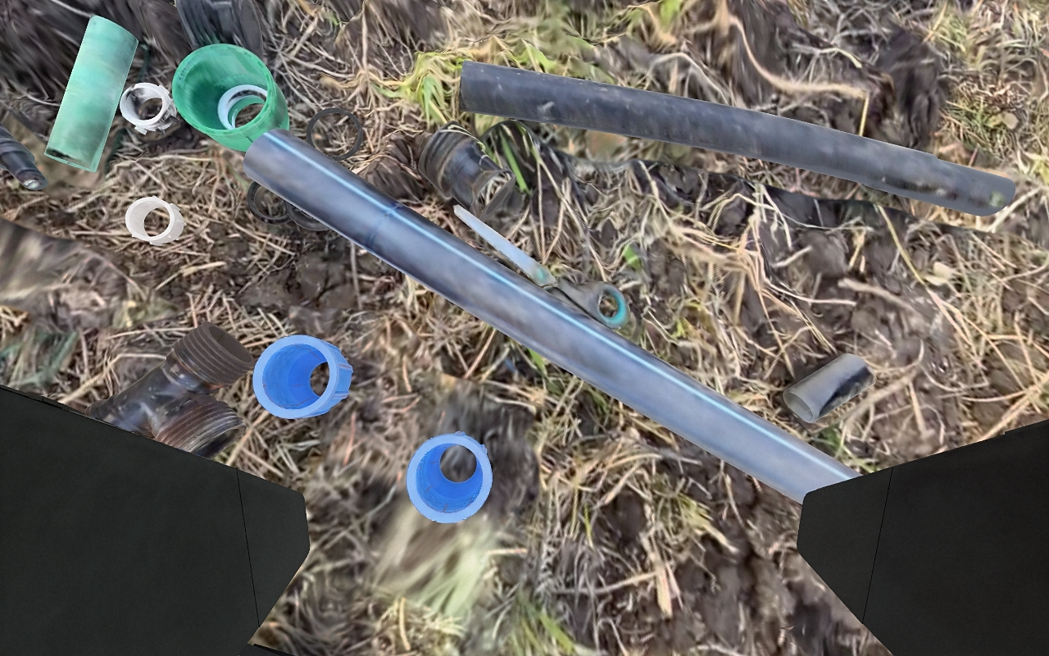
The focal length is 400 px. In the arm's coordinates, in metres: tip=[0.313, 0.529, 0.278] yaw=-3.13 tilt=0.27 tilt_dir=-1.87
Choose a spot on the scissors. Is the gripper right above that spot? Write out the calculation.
Scissors: pixel (583, 299)
Where the gripper would land: (504, 388)
Gap right in the image: about 0.064 m
Gap up in the image: about 0.069 m
Image right, in the arm's axes = (cos(yaw), sin(yaw)) = (cos(-3.13), sin(-3.13)) = (-1.000, -0.012)
Image up, in the arm's axes = (-sin(yaw), cos(yaw)) = (0.012, -1.000)
Move = gap right * image right + gap up * image up = 0.064 * (-1.000, -0.012) + 0.069 * (0.012, -1.000) = (-0.063, -0.070) m
Goal = tip + move = (0.313, 0.529) + (-0.063, -0.070) = (0.250, 0.459) m
Distance to move = sqrt((-0.063)^2 + (-0.070)^2) = 0.094 m
Lined up (within 0.02 m)? 0.094 >= 0.02, so no
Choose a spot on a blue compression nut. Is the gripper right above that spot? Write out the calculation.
Blue compression nut: pixel (286, 374)
Where the gripper would land: (504, 388)
Gap right in the image: about -0.156 m
Gap up in the image: about 0.011 m
Image right, in the arm's axes = (cos(yaw), sin(yaw)) = (cos(-3.13), sin(-3.13)) = (-1.000, -0.012)
Image up, in the arm's axes = (-sin(yaw), cos(yaw)) = (0.012, -1.000)
Move = gap right * image right + gap up * image up = -0.156 * (-1.000, -0.012) + 0.011 * (0.012, -1.000) = (0.156, -0.009) m
Goal = tip + move = (0.313, 0.529) + (0.156, -0.009) = (0.469, 0.520) m
Distance to move = sqrt(0.156^2 + (-0.009)^2) = 0.156 m
Lined up (within 0.02 m)? 0.156 >= 0.02, so no
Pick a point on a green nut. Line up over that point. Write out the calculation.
Green nut: pixel (244, 66)
Where the gripper would land: (504, 388)
Gap right in the image: about -0.200 m
Gap up in the image: about 0.245 m
Image right, in the arm's axes = (cos(yaw), sin(yaw)) = (cos(-3.13), sin(-3.13)) = (-1.000, -0.012)
Image up, in the arm's axes = (-sin(yaw), cos(yaw)) = (0.012, -1.000)
Move = gap right * image right + gap up * image up = -0.200 * (-1.000, -0.012) + 0.245 * (0.012, -1.000) = (0.203, -0.243) m
Goal = tip + move = (0.313, 0.529) + (0.203, -0.243) = (0.516, 0.286) m
Distance to move = sqrt(0.203^2 + (-0.243)^2) = 0.317 m
Lined up to begin with (within 0.02 m)? 0.317 >= 0.02, so no
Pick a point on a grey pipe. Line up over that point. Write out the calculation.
Grey pipe: pixel (364, 202)
Where the gripper would land: (504, 388)
Gap right in the image: about -0.067 m
Gap up in the image: about 0.090 m
Image right, in the arm's axes = (cos(yaw), sin(yaw)) = (cos(-3.13), sin(-3.13)) = (-1.000, -0.012)
Image up, in the arm's axes = (-sin(yaw), cos(yaw)) = (0.012, -1.000)
Move = gap right * image right + gap up * image up = -0.067 * (-1.000, -0.012) + 0.090 * (0.012, -1.000) = (0.068, -0.089) m
Goal = tip + move = (0.313, 0.529) + (0.068, -0.089) = (0.381, 0.440) m
Distance to move = sqrt(0.068^2 + (-0.089)^2) = 0.112 m
Lined up to begin with (within 0.02 m)? 0.112 >= 0.02, so no
